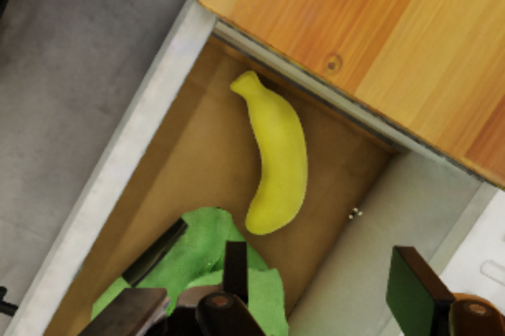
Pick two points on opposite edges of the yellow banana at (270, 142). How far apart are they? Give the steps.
Actual span: about 8.0 cm
Edge pixels: (264, 86), (280, 226)
Span in pixels = sqrt((280 - 264)^2 + (226 - 86)^2) = 141 px
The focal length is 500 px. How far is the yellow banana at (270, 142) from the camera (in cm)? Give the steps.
Depth = focal length * actual span / span in pixels = 500 * 8.0 / 141 = 28.4 cm
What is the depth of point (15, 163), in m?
0.75
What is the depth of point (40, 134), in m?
0.74
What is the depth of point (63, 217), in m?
0.78
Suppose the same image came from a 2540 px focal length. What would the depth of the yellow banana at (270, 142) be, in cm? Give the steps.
Depth = focal length * actual span / span in pixels = 2540 * 8.0 / 141 = 144.1 cm
